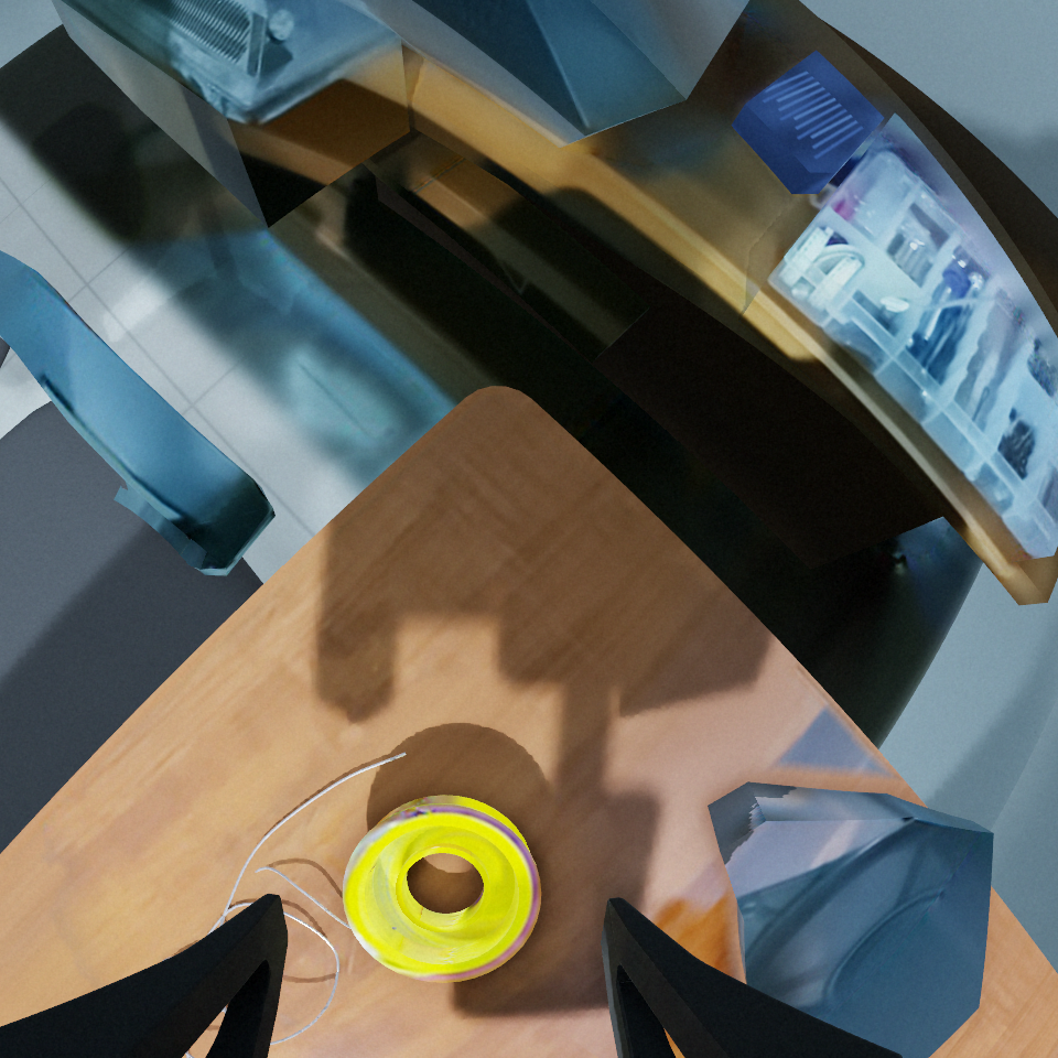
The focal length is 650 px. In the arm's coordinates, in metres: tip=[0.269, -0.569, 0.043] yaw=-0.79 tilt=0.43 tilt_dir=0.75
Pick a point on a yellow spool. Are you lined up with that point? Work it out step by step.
Yellow spool: pixel (494, 856)
Going straight down, the gripper lands at: (445, 867)
Error right in the image ≈ 0.013 m
Error up in the image ≈ 0.005 m
Image right, in the arm's axes = (cos(yaw), sin(yaw)) = (cos(-0.79), sin(-0.79)) = (0.704, -0.710)
Image up, in the arm's axes = (-sin(yaw), cos(yaw)) = (0.710, 0.704)
Move = error right × image right + error up × image up = 0.013 × (0.704, -0.710) + 0.005 × (0.710, 0.704) = (0.013, -0.006) m
Goal = tip + move = (0.269, -0.569) + (0.013, -0.006) = (0.282, -0.575) m
Distance to move = √(0.013² + (-0.006)²) = 0.014 m
Lined up (within 0.02 m)? 0.014 < 0.02, so yes
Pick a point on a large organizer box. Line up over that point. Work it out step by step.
Large organizer box: pixel (965, 385)
Going straight down, the gripper lands at: (445, 867)
Error right in the image ≈ 0.331 m
Error up in the image ≈ 0.219 m
Image right, in the arm's axes = (cos(yaw), sin(yaw)) = (cos(-0.79), sin(-0.79)) = (0.704, -0.710)
Image up, in the arm's axes = (-sin(yaw), cos(yaw)) = (0.710, 0.704)
Move = error right × image right + error up × image up = 0.331 × (0.704, -0.710) + 0.219 × (0.710, 0.704) = (0.389, -0.081) m
Goal = tip + move = (0.269, -0.569) + (0.389, -0.081) = (0.658, -0.650) m
Distance to move = √(0.389² + (-0.081)²) = 0.397 m
Lined up before the move (within 0.02 m)? 0.397 ≥ 0.02, so no
